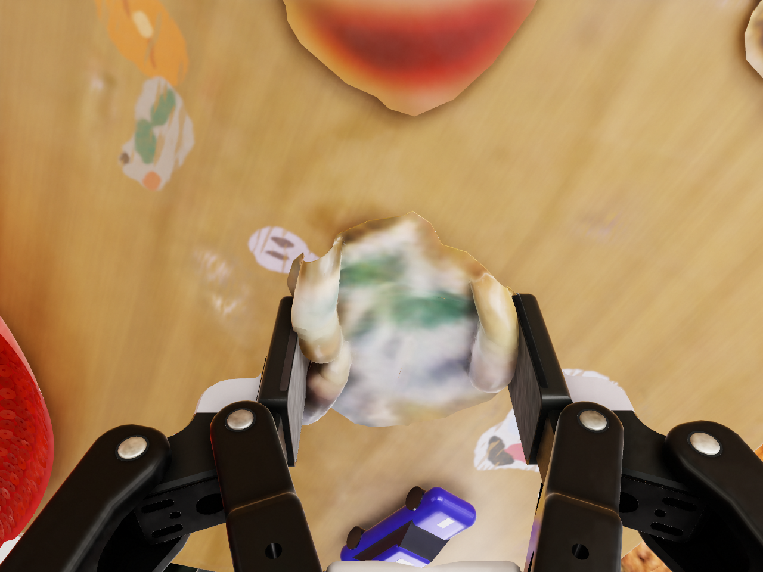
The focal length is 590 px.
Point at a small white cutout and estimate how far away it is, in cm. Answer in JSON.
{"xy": [365, 298], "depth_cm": 14.5}
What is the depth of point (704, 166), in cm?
16.4
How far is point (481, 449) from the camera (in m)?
0.235
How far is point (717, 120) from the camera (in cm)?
15.6
